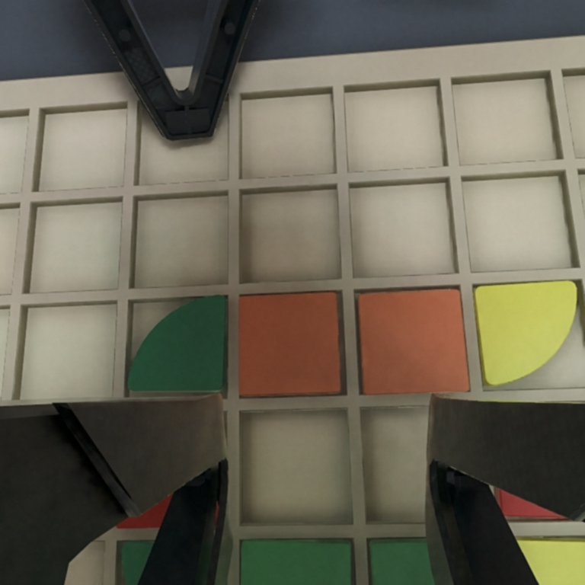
**Question:** How far away does point (225, 148) sit from the point where this was shot?
a: 25 centimeters
b: 54 centimeters
c: 17 centimeters
d: 36 centimeters
**Answer:** c

**Question:** How far away does the yellow quarter round tile @ (515, 330) sit from the point where this was shot?
a: 14 centimeters
b: 9 centimeters
**Answer:** a

**Question:** How far away does point (238, 53) sit from the point where this was shot?
a: 24 centimeters
b: 9 centimeters
c: 40 centimeters
d: 15 centimeters
**Answer:** d

**Question:** How far away does the orange square tile @ (394, 323) sit from the point where this was shot?
a: 29 centimeters
b: 7 centimeters
c: 14 centimeters
**Answer:** c

**Question:** How far away does the green quarter round tile @ (201, 351) sit from the point where this was shot?
a: 15 centimeters
b: 8 centimeters
**Answer:** a

**Question:** How far away does point (321, 206) sit from the point where this was shot?
a: 16 centimeters
b: 26 centimeters
c: 10 centimeters
**Answer:** a

**Question:** What's the lateral misalignment of the green quarter round tile @ (201, 351) relative to the jaws?
a: 3 centimeters to the left
b: 3 centimeters to the right
**Answer:** a

